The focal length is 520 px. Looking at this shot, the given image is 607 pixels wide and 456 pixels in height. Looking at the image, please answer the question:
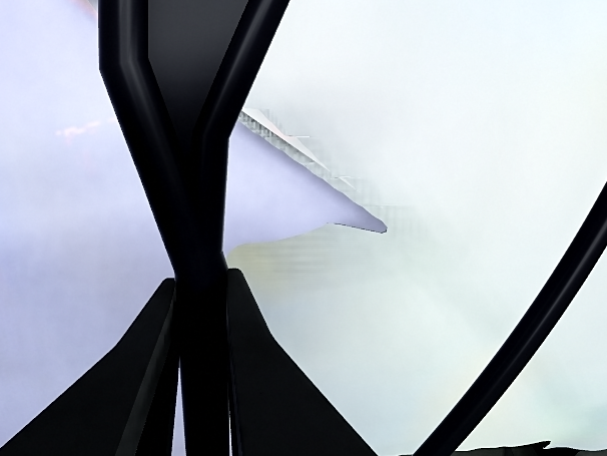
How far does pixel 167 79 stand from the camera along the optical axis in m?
0.101

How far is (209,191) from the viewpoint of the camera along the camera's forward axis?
4.31 inches

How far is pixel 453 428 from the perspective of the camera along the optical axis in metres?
0.144

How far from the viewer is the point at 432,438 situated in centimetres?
14.9

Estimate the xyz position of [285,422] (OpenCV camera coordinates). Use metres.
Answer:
(-0.002, 0.027, 0.069)

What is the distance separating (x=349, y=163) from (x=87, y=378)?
0.740ft

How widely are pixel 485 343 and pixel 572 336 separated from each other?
6.2 centimetres

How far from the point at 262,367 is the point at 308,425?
0.016 m

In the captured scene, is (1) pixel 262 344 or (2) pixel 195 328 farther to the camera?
(2) pixel 195 328

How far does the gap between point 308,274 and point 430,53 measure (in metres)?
0.153

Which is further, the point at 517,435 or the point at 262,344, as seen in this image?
the point at 517,435

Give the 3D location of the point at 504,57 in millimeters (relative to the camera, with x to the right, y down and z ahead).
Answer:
(108, -88, 249)

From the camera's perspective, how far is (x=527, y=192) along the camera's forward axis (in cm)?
27.7

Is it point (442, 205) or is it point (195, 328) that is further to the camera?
point (442, 205)

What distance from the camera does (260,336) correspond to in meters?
0.091

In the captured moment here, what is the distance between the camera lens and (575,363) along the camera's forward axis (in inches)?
12.87

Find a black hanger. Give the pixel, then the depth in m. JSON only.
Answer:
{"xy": [169, 49], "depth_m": 0.099}

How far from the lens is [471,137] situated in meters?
0.269
